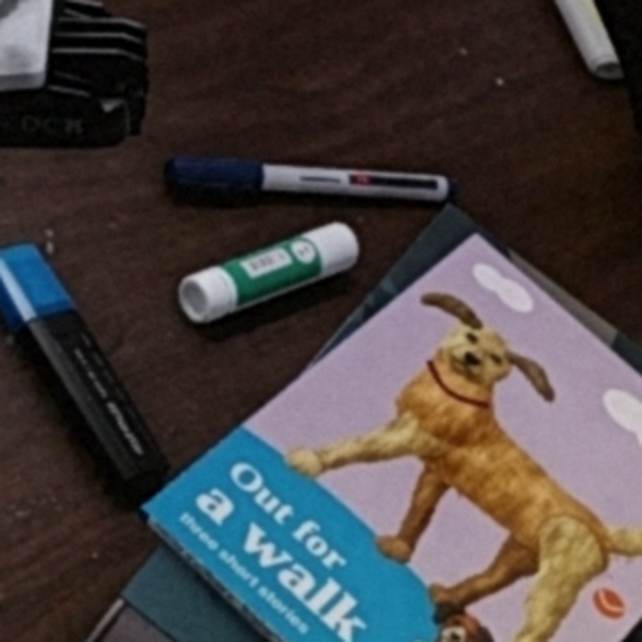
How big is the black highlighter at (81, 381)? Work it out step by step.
Real size ≈ 7.4 cm
Endpoints: (42, 317), (146, 485)
Size in pixels = √((146 − 42)² + (485 − 317)²) = 198 px
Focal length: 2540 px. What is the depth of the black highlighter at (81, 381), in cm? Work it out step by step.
Depth = focal length × real size ÷ size in pixels = 2540 × 7.4 ÷ 198 = 94.9 cm
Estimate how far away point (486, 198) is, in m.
1.133
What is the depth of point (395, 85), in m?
1.155
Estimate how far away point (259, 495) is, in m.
0.905
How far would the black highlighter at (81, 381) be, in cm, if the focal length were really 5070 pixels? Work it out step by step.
Depth = focal length × real size ÷ size in pixels = 5070 × 7.4 ÷ 198 = 189.5 cm
